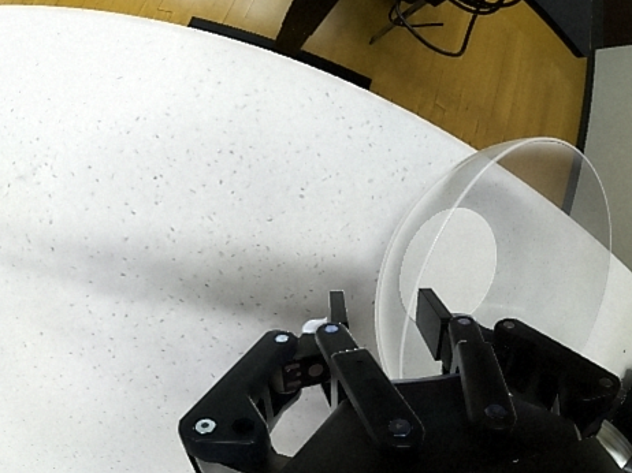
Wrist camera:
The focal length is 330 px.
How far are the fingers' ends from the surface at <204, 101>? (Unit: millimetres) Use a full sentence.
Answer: From the end effector fingertips to the surface at <204, 101> it is 149 millimetres.
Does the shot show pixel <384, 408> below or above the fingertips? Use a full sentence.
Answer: Pixel <384, 408> appears below the fingertips in the shot.
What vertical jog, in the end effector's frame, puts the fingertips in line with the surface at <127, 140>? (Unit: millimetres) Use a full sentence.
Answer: In the gripper's frame, the vertical correction needed to align with the surface at <127, 140> is 93 millimetres up.
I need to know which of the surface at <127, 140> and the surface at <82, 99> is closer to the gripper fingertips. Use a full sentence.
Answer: Considering the surface at <127, 140> and the surface at <82, 99>, the one nearest the gripper tips turns out to be the surface at <127, 140>.
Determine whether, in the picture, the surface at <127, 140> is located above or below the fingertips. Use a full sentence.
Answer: In the picture, the surface at <127, 140> is above the fingertips.
